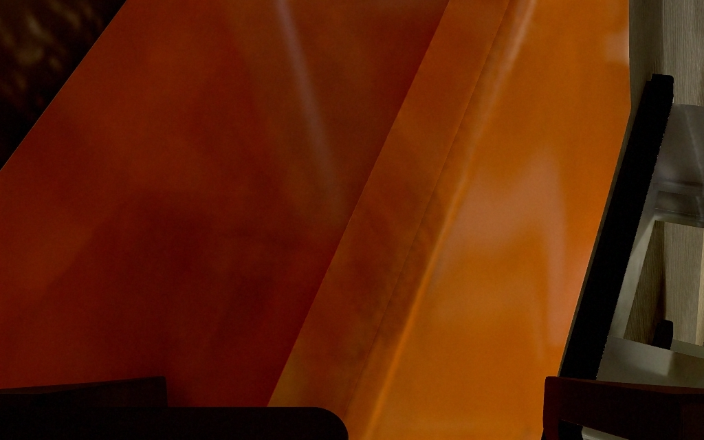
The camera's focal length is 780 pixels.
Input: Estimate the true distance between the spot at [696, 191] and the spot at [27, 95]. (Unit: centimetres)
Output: 142.4 centimetres.
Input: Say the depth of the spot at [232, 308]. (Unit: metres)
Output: 0.220 metres.
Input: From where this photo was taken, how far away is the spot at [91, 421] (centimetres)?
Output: 12.5 centimetres.
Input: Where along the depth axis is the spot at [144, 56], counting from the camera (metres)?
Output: 0.306 metres.
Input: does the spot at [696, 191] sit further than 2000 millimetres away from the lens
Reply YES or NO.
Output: NO.
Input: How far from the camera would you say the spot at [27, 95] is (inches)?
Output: 12.4 inches.
